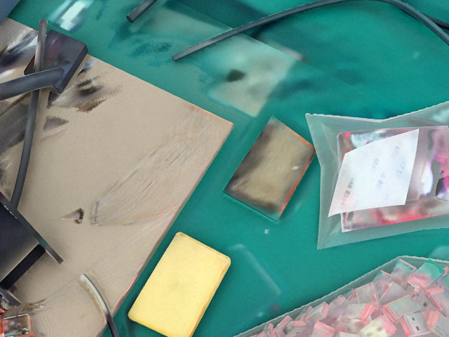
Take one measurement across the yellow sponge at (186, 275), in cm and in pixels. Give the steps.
Real span ≈ 6.1 cm
Endpoints: (156, 331), (203, 244)
Span in the image = √((203 - 156)² + (331 - 244)²) = 99 px
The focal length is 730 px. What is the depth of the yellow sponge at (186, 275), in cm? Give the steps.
Depth = focal length × real span / span in the image = 730 × 6.1 / 99 = 45.0 cm
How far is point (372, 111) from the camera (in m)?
0.51
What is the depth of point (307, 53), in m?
0.53
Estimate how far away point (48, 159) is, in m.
0.49
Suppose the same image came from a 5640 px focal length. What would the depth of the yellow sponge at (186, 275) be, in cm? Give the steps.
Depth = focal length × real span / span in the image = 5640 × 6.1 / 99 = 347.5 cm
